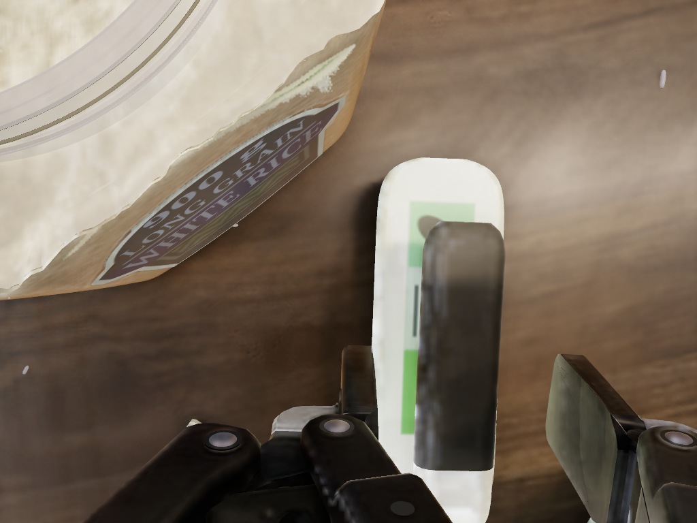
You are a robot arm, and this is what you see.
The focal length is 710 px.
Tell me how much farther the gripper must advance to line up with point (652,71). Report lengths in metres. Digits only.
0.091
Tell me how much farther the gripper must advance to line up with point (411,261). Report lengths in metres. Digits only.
0.044
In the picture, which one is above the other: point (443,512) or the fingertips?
The fingertips.
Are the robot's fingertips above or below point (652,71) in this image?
Below.
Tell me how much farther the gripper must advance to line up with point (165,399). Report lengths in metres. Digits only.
0.057
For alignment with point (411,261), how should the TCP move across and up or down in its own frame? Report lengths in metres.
0.008 left, 0.018 up
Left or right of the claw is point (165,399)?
left
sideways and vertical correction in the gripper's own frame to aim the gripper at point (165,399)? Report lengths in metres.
0.085 left, 0.032 down
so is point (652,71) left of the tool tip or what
No.
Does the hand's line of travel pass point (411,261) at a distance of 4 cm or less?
Yes.
